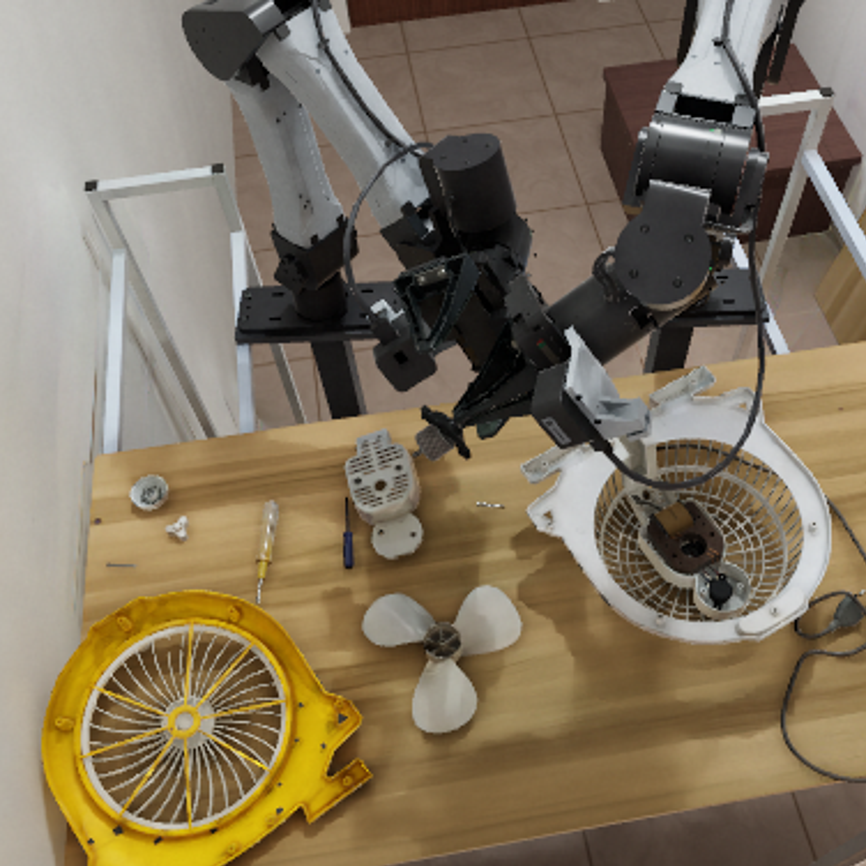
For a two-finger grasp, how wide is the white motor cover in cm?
7.1cm.
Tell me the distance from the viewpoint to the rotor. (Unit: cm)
66.8cm.
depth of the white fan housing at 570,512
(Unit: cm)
90.0cm.
